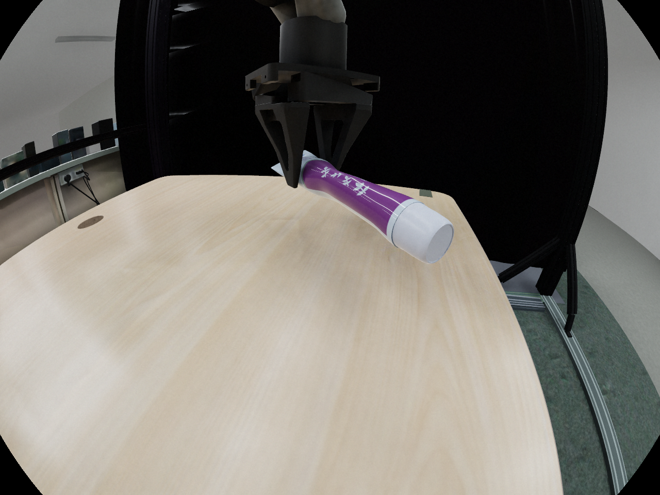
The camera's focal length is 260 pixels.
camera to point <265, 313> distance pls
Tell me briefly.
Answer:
Depth: 150 millimetres.
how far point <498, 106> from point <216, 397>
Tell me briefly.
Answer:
approx 1502 millimetres
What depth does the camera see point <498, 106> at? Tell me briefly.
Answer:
Somewhere near 1003 millimetres.
